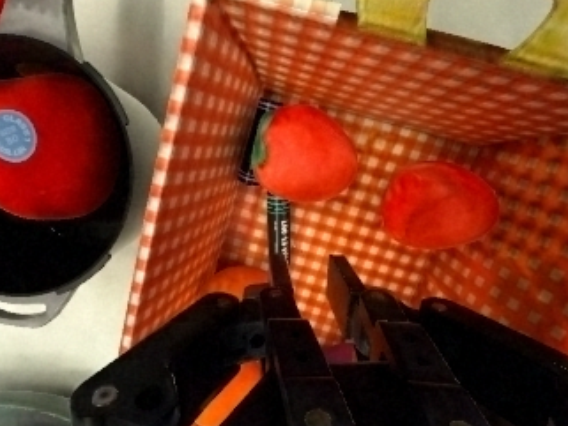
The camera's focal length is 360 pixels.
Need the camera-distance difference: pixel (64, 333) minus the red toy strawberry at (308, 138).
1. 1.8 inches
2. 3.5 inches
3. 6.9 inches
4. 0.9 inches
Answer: 2. 3.5 inches
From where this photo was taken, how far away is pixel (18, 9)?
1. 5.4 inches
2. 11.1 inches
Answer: 1. 5.4 inches
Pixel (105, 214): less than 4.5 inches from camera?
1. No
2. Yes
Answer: 1. No
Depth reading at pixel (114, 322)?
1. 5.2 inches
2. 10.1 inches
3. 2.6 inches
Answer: 2. 10.1 inches
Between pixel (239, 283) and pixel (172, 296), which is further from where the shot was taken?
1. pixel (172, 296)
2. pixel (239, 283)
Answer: 2. pixel (239, 283)
